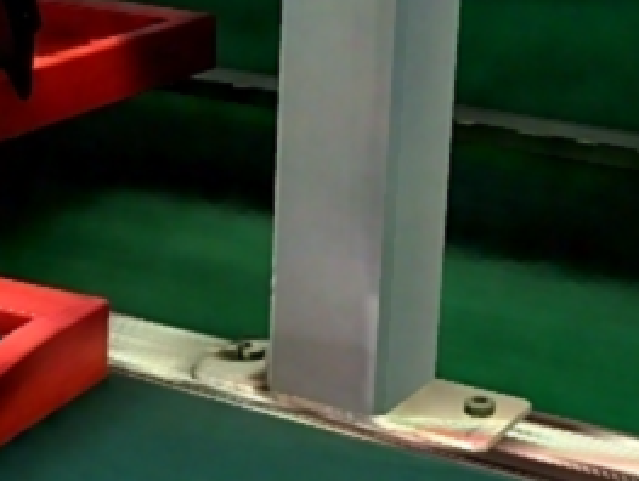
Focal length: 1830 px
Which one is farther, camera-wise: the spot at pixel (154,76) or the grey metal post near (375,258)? The spot at pixel (154,76).
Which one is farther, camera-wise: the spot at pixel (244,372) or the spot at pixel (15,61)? The spot at pixel (15,61).
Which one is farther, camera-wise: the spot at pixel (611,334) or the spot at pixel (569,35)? The spot at pixel (569,35).
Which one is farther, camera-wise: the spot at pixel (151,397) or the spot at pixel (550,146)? The spot at pixel (550,146).
